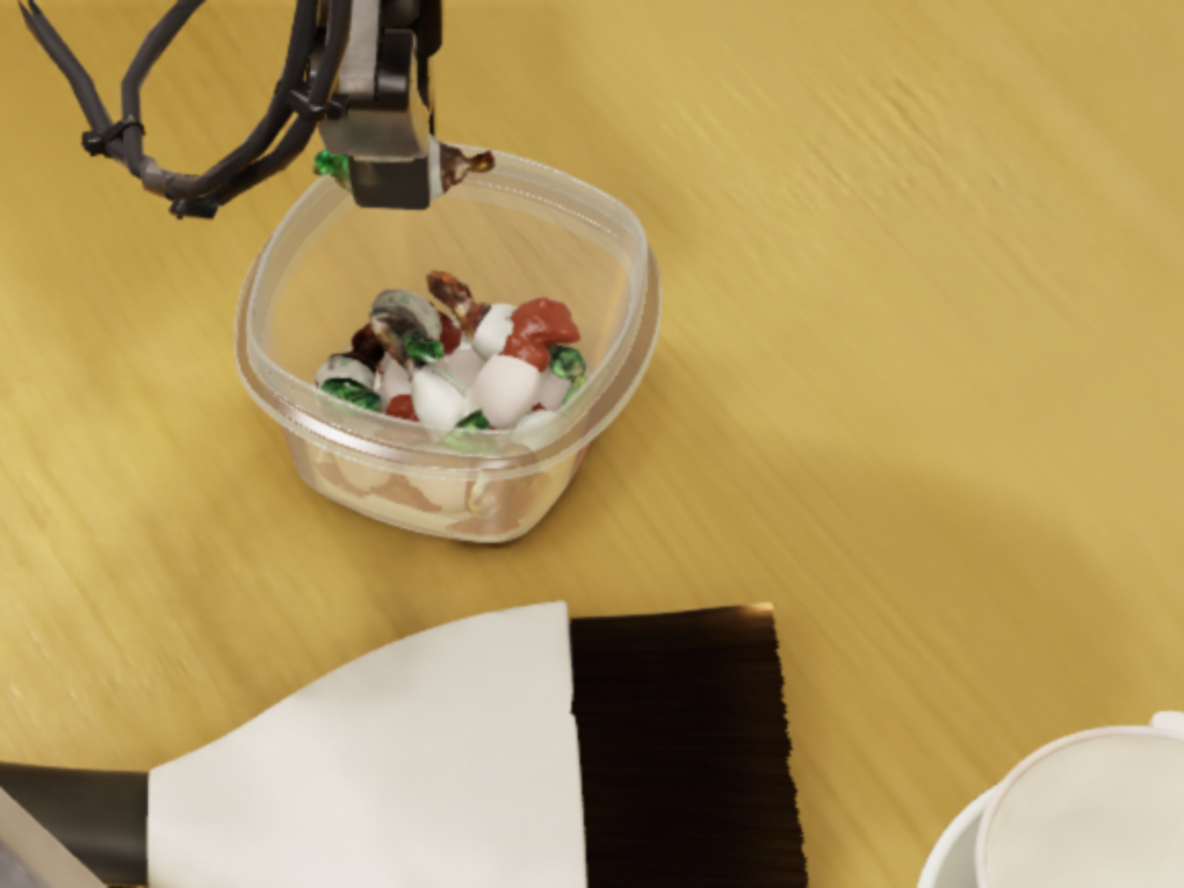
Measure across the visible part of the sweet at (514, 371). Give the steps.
Real size ≈ 4.4 cm
Edges: (484, 414), (563, 302)
Apparent size = √((563 - 484)² + (414 - 302)²) = 137 px
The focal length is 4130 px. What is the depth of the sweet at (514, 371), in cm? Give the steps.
Distance from the camera = focal length × real size / apparent size = 4130 × 4.4 / 137 = 132.6 cm
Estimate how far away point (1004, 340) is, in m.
1.302
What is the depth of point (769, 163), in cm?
135.4
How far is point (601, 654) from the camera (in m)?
1.188
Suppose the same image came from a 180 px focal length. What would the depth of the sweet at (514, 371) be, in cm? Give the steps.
Distance from the camera = focal length × real size / apparent size = 180 × 4.4 / 137 = 5.8 cm
